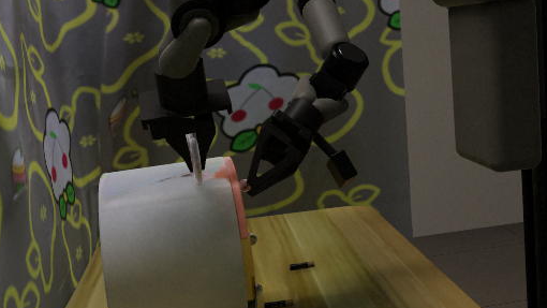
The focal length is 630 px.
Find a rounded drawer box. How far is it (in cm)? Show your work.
Pixel: (167, 246)
Edges: (101, 265), (250, 246)
Size in the image = sqrt((250 - 101)**2 + (265 - 246)**2) = 150 px
Actual size ~ 17.2 cm
Depth = focal length * actual size / size in the image = 630 * 17.2 / 150 = 72.2 cm
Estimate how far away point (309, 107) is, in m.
0.896
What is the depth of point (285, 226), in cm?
135.4
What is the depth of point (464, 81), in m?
1.101
